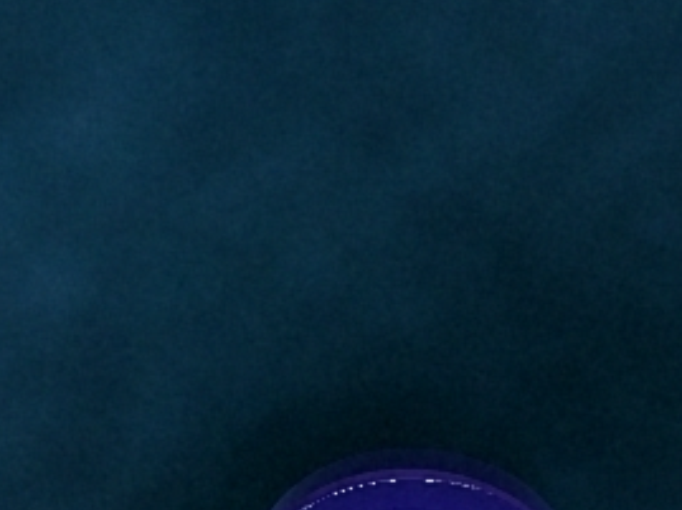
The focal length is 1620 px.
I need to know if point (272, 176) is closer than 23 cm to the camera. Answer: Yes
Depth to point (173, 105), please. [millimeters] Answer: 129 mm
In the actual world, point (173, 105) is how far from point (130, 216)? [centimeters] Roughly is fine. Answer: 1 cm
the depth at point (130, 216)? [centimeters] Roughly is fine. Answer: 13 cm
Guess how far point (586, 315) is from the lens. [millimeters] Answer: 135 mm
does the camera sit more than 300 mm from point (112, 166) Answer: No
